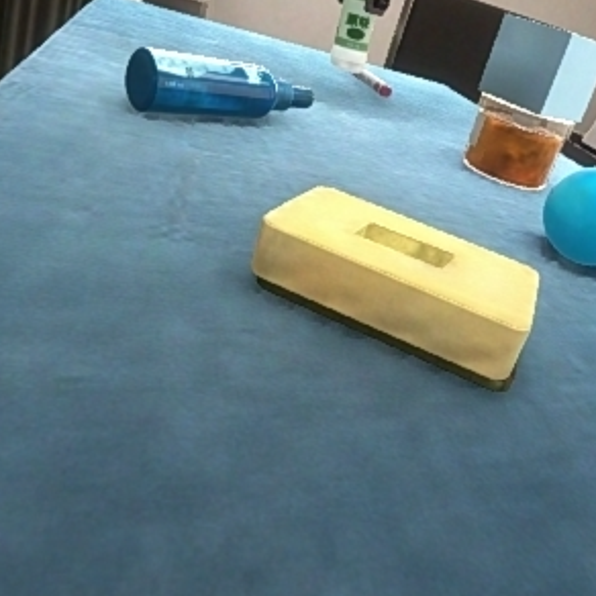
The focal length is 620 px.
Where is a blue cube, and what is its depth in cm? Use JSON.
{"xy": [564, 76], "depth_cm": 51.3}
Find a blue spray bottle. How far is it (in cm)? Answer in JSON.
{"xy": [225, 98], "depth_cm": 43.9}
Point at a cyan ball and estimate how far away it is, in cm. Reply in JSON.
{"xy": [588, 215], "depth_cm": 36.8}
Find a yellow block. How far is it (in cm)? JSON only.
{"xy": [396, 301], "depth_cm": 22.7}
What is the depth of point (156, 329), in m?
0.202
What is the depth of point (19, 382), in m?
0.163
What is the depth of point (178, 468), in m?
0.153
